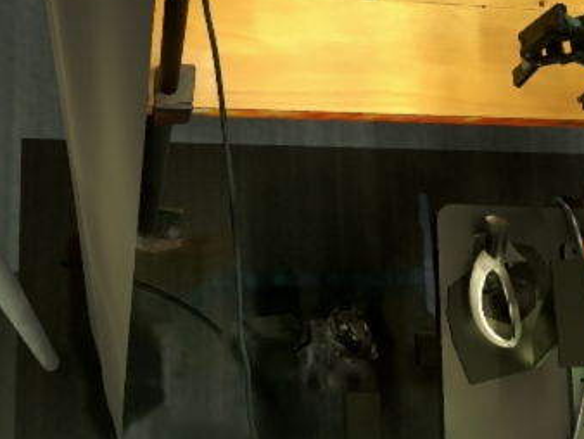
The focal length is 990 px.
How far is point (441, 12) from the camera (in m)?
1.20
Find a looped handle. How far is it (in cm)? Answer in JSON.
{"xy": [493, 260], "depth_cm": 112.4}
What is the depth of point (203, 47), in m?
1.11
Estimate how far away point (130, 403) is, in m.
1.84
